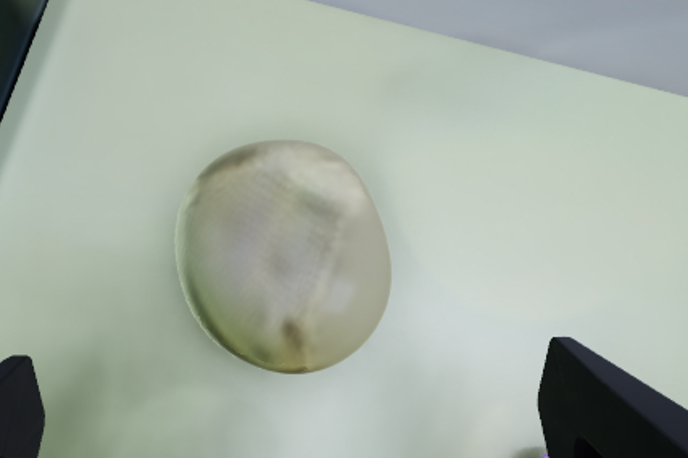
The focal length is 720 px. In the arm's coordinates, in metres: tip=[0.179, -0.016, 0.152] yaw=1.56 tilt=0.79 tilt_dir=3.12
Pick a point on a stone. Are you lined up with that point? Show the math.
Stone: at (261, 255)
Spot straight below the gripper: (290, 383)
Gap right in the picture ≈ -0.006 m
Gap up in the picture ≈ 0.027 m
Picture right, in the arm's axes = (cos(yaw), sin(yaw)) = (cos(1.56), sin(1.56)) = (0.011, 1.000)
Picture up, in the arm's axes = (-sin(yaw), cos(yaw)) = (-1.000, 0.011)
Move = gap right × picture right + gap up × picture up = -0.006 × (0.011, 1.000) + 0.027 × (-1.000, 0.011) = (-0.027, -0.006) m
New position = tip + move = (0.179, -0.016) + (-0.027, -0.006) = (0.152, -0.022) m
Length of the move = √((-0.027)² + (-0.006)²) = 0.028 m
Lined up (within 0.02 m)? 0.028 ≥ 0.02, so no
